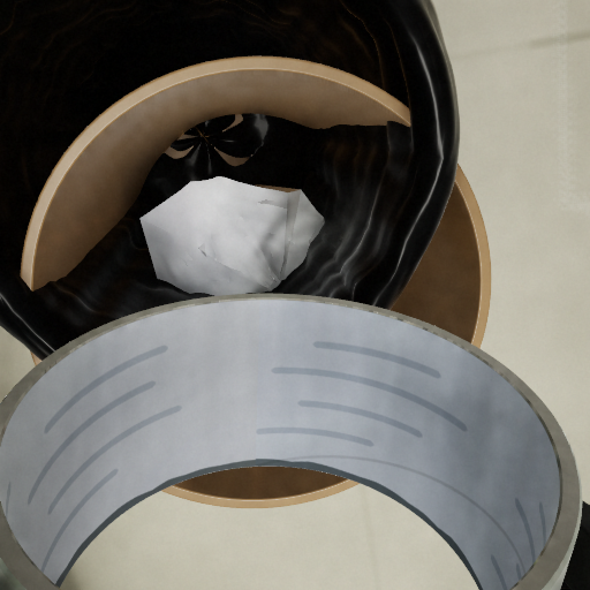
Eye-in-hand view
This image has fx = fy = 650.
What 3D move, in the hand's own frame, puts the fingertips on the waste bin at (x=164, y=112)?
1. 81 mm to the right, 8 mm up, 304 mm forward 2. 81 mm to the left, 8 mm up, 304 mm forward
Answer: 2
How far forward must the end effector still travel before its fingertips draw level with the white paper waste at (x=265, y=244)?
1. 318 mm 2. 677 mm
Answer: 1
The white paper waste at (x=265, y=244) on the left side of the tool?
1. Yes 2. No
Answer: 1
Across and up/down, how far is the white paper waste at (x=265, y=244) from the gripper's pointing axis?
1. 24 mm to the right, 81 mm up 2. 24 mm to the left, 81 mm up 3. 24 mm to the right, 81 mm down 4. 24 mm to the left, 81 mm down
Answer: 4
